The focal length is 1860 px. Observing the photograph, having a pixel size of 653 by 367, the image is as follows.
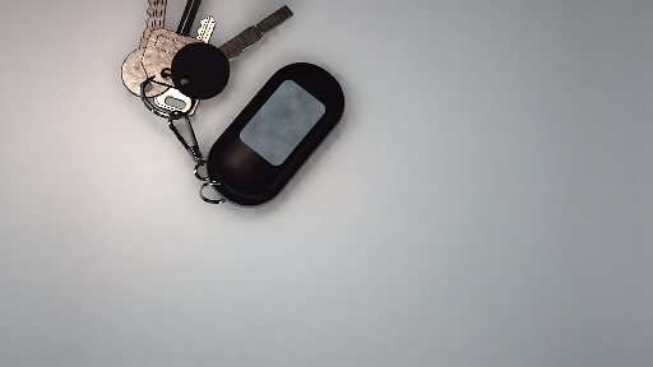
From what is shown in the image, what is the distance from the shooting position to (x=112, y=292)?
79.7cm

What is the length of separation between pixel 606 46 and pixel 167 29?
197 mm

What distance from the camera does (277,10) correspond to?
2.730 ft

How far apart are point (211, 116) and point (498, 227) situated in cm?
13.5

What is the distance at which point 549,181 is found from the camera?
818 mm

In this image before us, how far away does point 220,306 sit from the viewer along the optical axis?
31.39 inches

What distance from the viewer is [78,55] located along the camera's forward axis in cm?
82.6

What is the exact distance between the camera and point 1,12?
0.831 metres

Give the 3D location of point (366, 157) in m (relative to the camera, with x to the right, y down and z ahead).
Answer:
(0.018, -0.012, 0.818)

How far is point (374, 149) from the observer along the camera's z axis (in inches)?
32.26

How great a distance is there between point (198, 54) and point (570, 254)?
185mm

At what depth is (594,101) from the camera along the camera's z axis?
0.830 m

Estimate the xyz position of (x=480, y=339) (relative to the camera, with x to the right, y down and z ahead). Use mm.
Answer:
(66, 67, 798)

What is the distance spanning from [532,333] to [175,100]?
0.187 m

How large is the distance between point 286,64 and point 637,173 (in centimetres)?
16.3

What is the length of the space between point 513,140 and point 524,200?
28 millimetres

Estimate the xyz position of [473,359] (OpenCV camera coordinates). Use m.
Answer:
(0.063, 0.076, 0.795)

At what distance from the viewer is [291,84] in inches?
31.97
